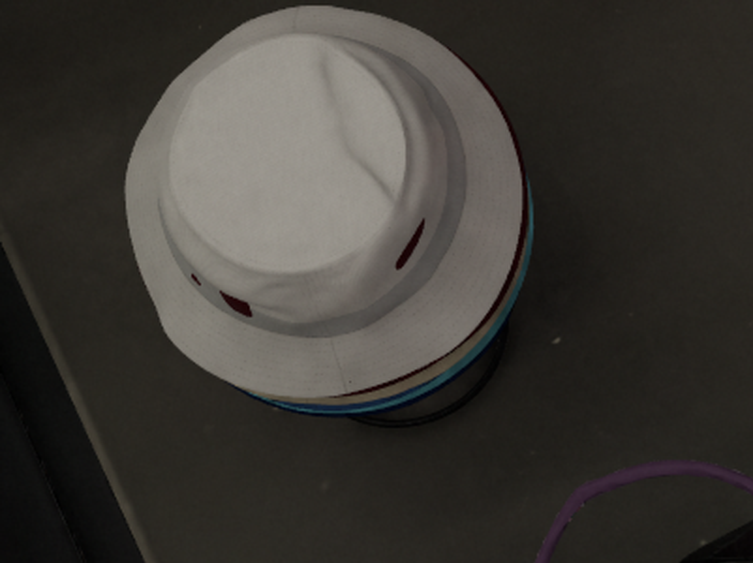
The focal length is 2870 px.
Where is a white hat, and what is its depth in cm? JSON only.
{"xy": [248, 166], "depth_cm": 160.0}
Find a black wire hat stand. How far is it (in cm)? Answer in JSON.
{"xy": [502, 348], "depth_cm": 191.2}
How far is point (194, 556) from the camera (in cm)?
187.7
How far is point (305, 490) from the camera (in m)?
1.889
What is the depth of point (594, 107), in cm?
197.1
